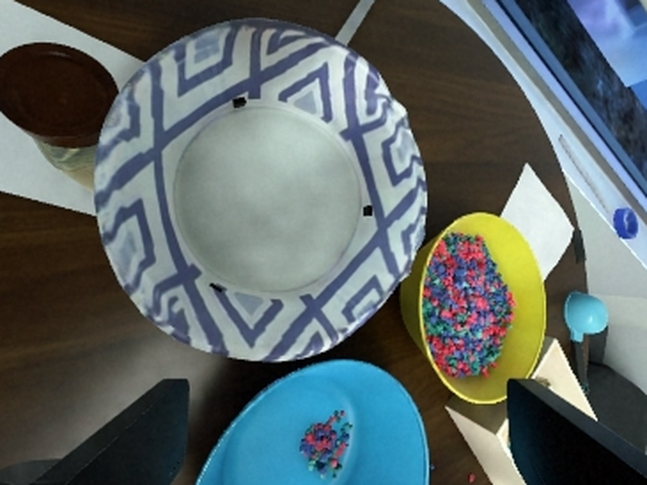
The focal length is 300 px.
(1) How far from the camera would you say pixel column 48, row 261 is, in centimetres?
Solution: 21.0 centimetres.
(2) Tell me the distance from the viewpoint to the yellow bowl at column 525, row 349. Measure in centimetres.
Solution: 31.5 centimetres.
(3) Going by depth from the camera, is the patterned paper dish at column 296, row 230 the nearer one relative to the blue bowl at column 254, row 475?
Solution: Yes.
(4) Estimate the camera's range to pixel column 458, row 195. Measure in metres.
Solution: 0.366 metres.
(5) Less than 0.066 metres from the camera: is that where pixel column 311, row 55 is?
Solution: No.
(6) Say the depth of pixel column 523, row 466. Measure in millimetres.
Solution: 74 millimetres.
